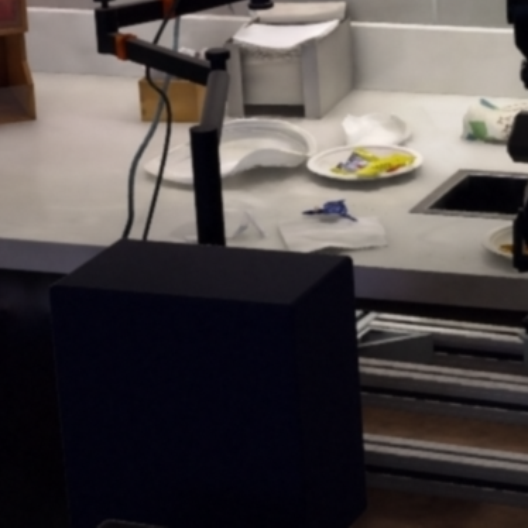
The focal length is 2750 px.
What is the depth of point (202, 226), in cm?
274.5
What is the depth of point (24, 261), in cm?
342.1
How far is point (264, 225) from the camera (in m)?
3.430
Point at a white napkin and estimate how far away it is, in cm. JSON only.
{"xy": [352, 235], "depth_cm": 335.7}
